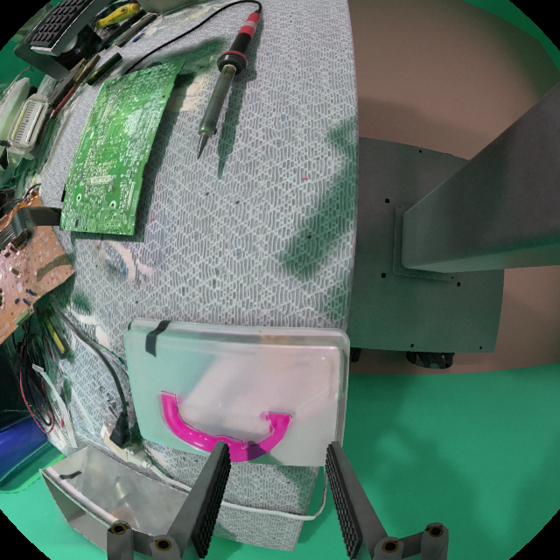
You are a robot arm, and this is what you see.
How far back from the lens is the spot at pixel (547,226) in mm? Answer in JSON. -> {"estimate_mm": 120}
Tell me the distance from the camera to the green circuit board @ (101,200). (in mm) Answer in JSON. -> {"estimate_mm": 177}
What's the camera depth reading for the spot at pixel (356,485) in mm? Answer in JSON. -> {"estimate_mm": 84}
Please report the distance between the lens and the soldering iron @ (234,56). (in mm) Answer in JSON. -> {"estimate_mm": 149}
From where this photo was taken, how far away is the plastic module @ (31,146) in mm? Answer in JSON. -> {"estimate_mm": 193}
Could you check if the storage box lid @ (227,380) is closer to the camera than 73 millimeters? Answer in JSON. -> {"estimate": false}
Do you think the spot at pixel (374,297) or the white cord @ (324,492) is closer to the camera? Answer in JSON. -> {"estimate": "white cord @ (324,492)"}
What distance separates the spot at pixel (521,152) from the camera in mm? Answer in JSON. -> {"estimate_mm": 140}
